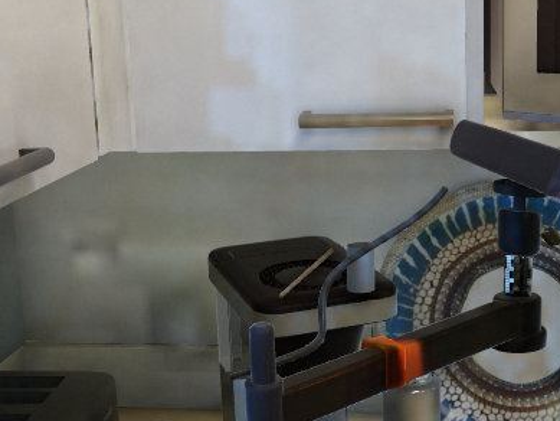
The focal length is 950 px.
What's the depth to the water bottle near (408, 418), in millimeters? -> 1232 mm
distance from camera to pixel (218, 62), in millimeters? -> 1092 mm
Range to the cabinet door near (10, 2), in millimeters? -> 893 mm
Does pixel (180, 310) lie beyond 3000 mm of the camera? Reply YES or NO. -> NO
Of pixel (475, 113) and pixel (340, 375), which has the smaller depth? -> pixel (340, 375)
Any idea how far the cabinet door near (10, 2) is from the water bottle near (408, 418), in millimeters? -> 711 mm
Give the depth of pixel (138, 173) relative to the camera. (Unit: millimeters) -> 1544 mm
